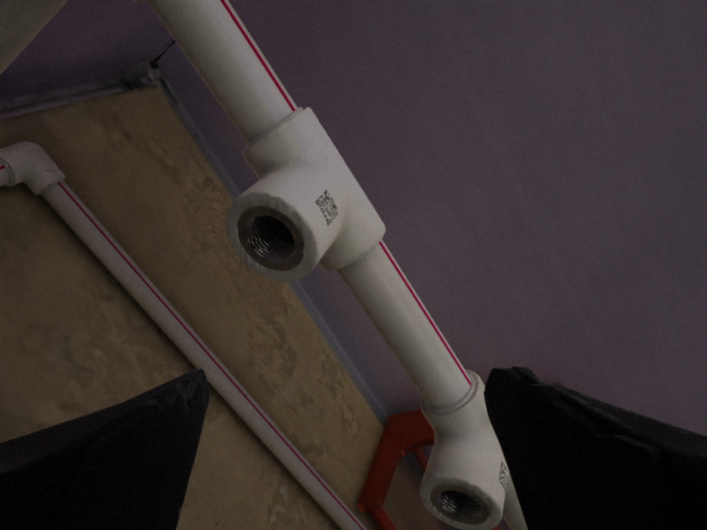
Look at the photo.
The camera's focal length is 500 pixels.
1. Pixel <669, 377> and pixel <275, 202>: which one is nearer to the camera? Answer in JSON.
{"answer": "pixel <275, 202>"}
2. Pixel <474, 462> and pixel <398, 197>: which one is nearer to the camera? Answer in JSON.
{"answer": "pixel <474, 462>"}
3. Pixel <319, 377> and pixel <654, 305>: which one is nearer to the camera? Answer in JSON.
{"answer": "pixel <654, 305>"}
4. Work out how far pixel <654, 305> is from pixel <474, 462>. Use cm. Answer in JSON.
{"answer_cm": 54.8}
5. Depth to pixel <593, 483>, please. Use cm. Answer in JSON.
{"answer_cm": 8.9}
